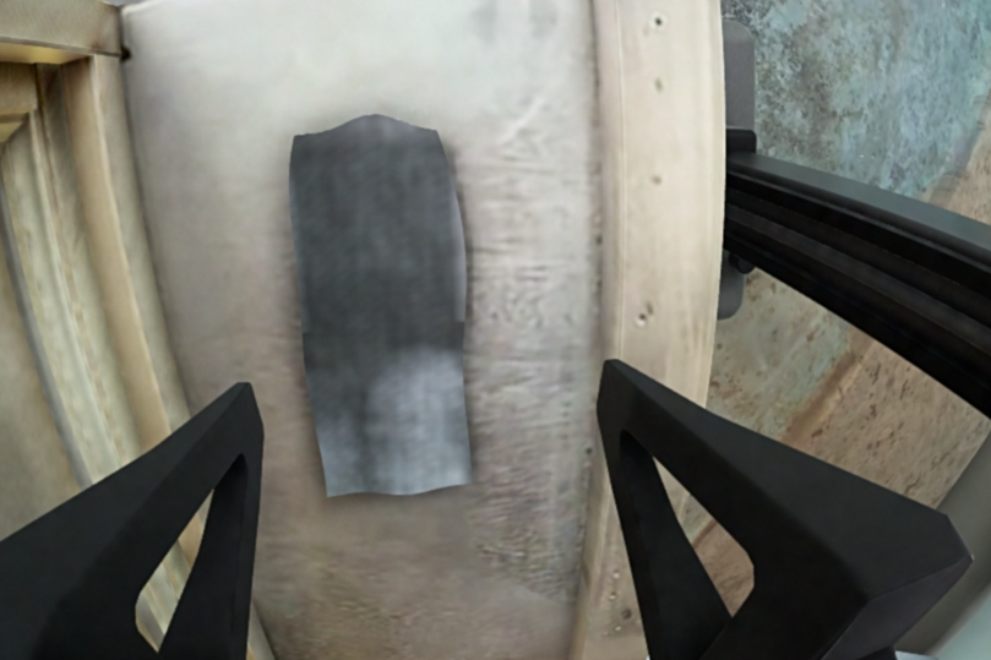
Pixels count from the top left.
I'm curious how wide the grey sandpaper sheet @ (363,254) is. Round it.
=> 5 cm
